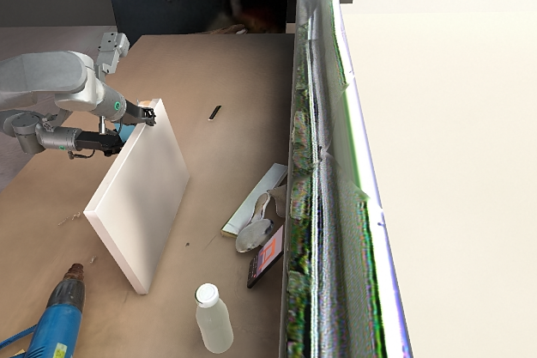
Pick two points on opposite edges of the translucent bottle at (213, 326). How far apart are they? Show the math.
Physical size ≈ 5.0 cm
Opposite edges: (200, 331), (229, 322)
Apparent size = sqrt((229 - 200)^2 + (331 - 322)^2) = 30 px
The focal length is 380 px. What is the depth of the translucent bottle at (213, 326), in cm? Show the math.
Depth = focal length * physical size / apparent size = 380 * 5.0 / 30 = 63.3 cm
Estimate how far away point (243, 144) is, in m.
1.197
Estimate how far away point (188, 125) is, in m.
1.290
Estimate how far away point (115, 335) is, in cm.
72.8
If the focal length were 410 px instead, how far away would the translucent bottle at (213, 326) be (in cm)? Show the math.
Depth = focal length * physical size / apparent size = 410 * 5.0 / 30 = 68.3 cm
